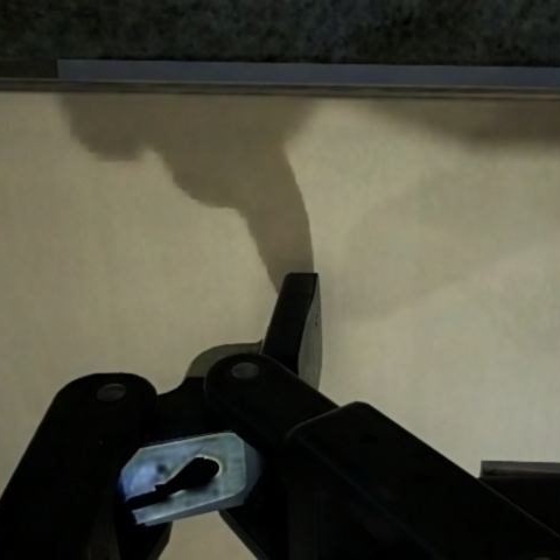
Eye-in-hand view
[request] Gripper needs to face the point at x=141, y=32. What's the shift across and up/down?
[reply] Go 182 mm to the left and 17 mm up.
[request] how far is the point at x=308, y=40 in front of gripper along the direction its pointing
[reply] 313 mm or so.
[request] Could you work out how far sideways the hand must move to line up with the point at x=338, y=60?
[reply] Something like 63 mm to the left.
[request] If I wanted my jaws lined up with the point at x=308, y=40, how far would I slide sideways?
[reply] Roughly 81 mm to the left for the point at x=308, y=40.
[request] Determine, in the wrist camera frame, whether the TCP must shift up or down to point straight at the point at x=308, y=40.
[reply] Direction: up.
[request] I'd like the distance from the camera to the point at x=338, y=60.
[reply] Depth: 451 mm.
[request] Along the approach direction, how far must the gripper still advance to reach the point at x=141, y=32?
[reply] About 314 mm along the axis.
